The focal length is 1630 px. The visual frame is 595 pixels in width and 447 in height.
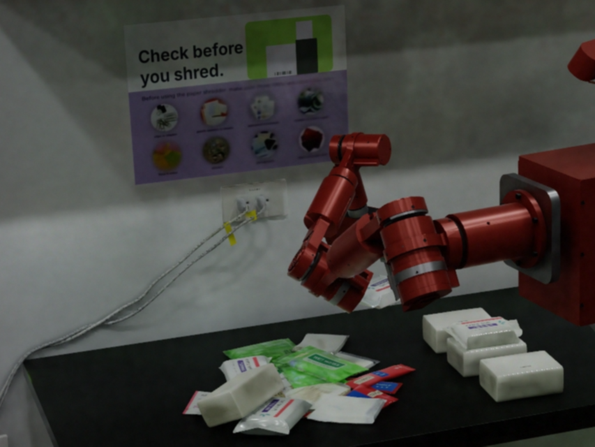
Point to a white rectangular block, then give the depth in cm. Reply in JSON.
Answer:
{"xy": [531, 377], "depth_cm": 276.2}

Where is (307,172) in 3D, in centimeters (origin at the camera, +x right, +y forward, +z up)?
(1.9, 312.1, 9.8)

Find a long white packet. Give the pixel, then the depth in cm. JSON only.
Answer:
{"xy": [361, 413], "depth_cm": 271.0}

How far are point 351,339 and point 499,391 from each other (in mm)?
409

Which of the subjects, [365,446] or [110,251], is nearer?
[365,446]

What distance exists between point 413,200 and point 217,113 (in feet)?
2.557

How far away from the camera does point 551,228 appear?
2.366 m

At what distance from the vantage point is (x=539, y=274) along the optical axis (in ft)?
7.928

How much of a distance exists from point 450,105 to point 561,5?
11.57 inches

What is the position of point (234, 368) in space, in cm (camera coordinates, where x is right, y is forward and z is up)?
(-11.0, 286.2, -25.4)

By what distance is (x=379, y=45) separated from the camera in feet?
10.158

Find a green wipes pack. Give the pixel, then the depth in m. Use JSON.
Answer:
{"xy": [300, 377], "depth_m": 2.863}

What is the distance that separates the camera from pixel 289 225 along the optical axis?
3.139 m

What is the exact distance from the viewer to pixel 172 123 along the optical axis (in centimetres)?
301.3

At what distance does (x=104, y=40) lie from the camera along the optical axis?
293.4 cm

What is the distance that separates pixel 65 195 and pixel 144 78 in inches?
10.14

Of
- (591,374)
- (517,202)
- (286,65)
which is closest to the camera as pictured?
(517,202)

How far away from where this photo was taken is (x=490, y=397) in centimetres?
278.5

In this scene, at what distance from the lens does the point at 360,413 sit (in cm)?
270.9

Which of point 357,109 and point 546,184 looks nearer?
point 546,184
